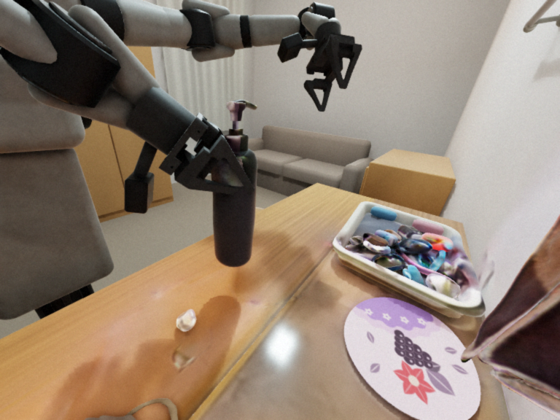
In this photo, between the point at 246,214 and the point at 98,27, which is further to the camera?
the point at 246,214

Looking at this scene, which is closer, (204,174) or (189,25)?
(204,174)

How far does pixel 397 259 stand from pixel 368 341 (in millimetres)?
208

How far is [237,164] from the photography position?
24.0 centimetres

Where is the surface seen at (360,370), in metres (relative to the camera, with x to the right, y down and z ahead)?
(0.103, 0.205, 0.268)

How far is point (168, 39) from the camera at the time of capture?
449 millimetres

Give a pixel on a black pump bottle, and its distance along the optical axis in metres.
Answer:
[230,246], 0.300 metres

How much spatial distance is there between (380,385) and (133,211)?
14.32 inches

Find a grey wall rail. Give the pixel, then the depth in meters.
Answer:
[533,22], 0.547 meters

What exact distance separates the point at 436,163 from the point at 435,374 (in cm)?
156.5

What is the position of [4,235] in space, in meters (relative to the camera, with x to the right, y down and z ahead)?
(-0.416, 0.038, 0.315)

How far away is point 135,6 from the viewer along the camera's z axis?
37.8cm

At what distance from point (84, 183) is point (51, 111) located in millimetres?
127

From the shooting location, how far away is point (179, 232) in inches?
75.77

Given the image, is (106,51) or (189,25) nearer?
(106,51)

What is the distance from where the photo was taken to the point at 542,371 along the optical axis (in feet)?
0.488

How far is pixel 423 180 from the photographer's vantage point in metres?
1.170

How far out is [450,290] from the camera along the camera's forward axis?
350 mm

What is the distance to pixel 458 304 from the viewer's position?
32.8 centimetres
